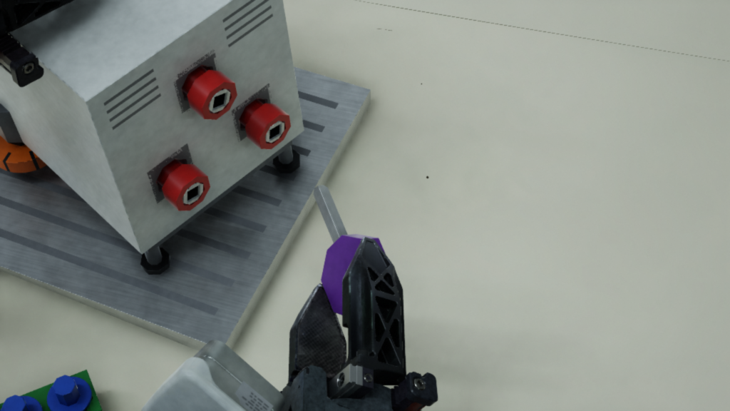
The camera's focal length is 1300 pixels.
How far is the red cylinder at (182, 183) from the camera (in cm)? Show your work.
Physical size ≈ 2.4 cm
Edges: (167, 201), (197, 167)
Apparent size = √((197 − 167)² + (201 − 167)²) = 45 px
Distance = focal length × physical size / apparent size = 1300 × 2.4 / 45 = 69.3 cm
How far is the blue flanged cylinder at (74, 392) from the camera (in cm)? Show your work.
Physical size ≈ 2.3 cm
Edges: (47, 392), (91, 392)
Apparent size = 91 − 47 = 44 px
Distance = focal length × physical size / apparent size = 1300 × 2.3 / 44 = 68.0 cm
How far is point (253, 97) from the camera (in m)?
0.70
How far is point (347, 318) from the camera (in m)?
0.57
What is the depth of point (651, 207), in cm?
77.4
